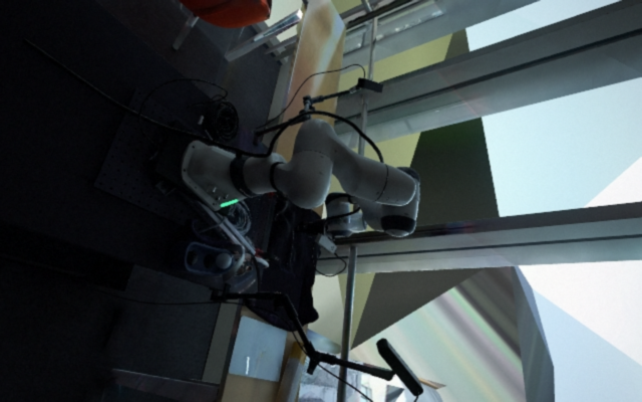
Checking: how far is the coiled grey cable at pixel <248, 220> from my camera right now? Use feet. Round it. Just the number. -> 4
how far away is the coiled black cable at pixel <227, 108> from the camera in this shot
Use feet. Round it. Just the number. -> 4
Say how far the white board at pixel <268, 357> is from the coiled grey cable at pixel <248, 220>. Use feet. Round it. Just the number. -> 2
How far is the coiled black cable at pixel <227, 108> from the point at <258, 82>? Use feet. Round it. Just the number. -> 6
checking depth order, the white board at pixel <268, 357> or the point at <324, 76> nearer the camera? -> white board at pixel <268, 357>
